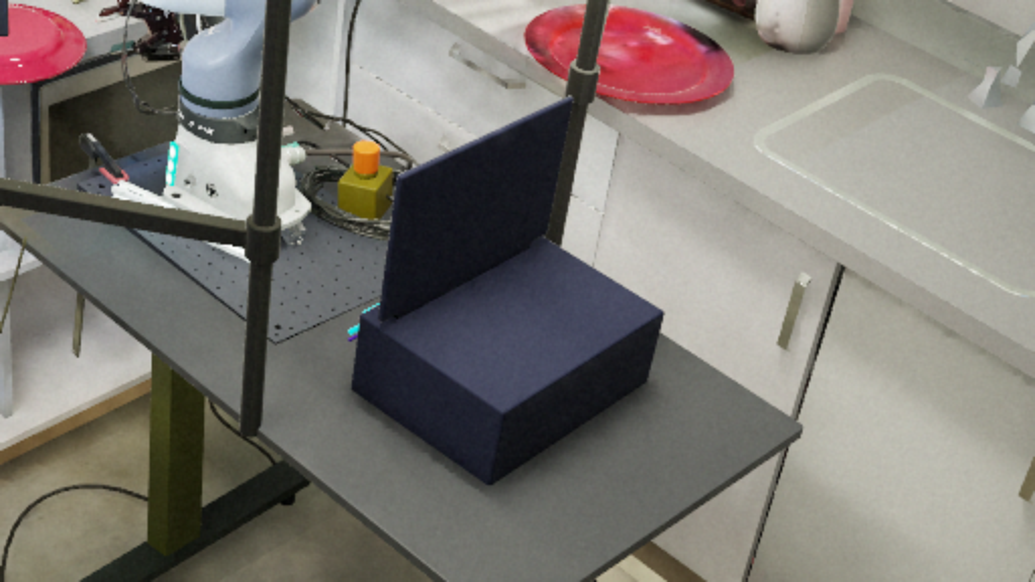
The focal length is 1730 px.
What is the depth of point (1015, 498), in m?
2.63
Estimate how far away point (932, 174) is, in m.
2.81
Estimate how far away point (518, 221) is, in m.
2.33
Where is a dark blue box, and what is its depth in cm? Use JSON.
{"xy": [558, 332], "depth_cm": 224.7}
